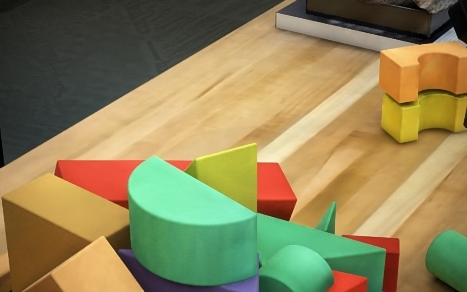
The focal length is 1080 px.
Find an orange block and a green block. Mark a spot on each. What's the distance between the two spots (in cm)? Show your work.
Orange block: pixel (406, 81), depth ≈ 94.9 cm
Green block: pixel (182, 209), depth ≈ 51.8 cm
Difference in the image plane ≈ 19.6 cm
Depth difference = 94.9 - 51.8 = 43.1 cm
Total distance = √(difference in the image plane² + depth difference²) = √(19.6² + 43.1²) = 47.3 cm
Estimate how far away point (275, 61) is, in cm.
114.5
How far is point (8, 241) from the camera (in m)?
0.61
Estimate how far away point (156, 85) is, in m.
1.09
